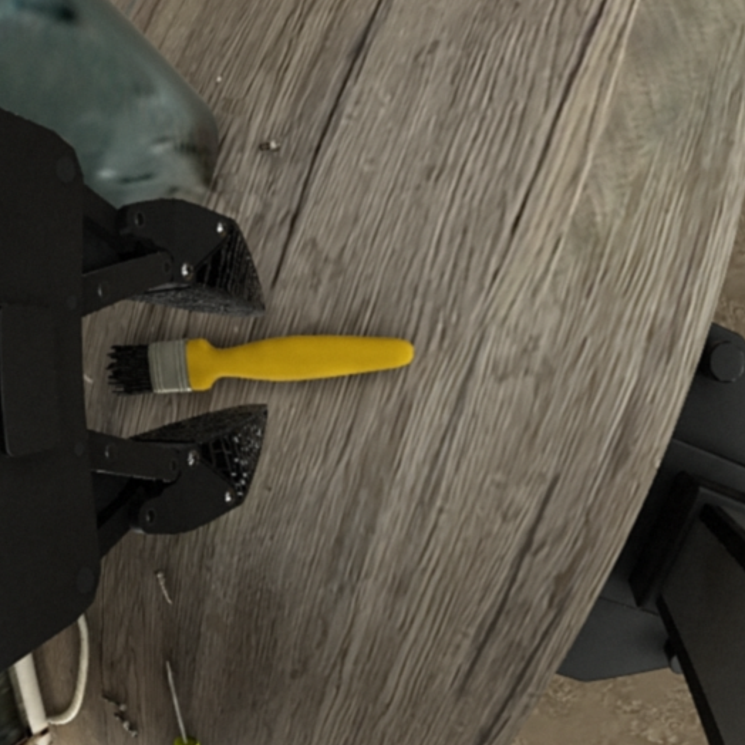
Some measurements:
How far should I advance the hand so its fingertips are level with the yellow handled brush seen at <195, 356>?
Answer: 0.023 m
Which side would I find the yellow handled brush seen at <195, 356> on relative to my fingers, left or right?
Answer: Left
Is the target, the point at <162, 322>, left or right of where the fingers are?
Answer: Left
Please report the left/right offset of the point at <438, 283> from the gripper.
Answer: Right: 0.073 m
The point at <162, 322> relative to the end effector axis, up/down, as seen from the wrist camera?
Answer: Up: 0.022 m
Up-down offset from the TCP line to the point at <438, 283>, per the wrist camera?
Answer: Up: 0.032 m
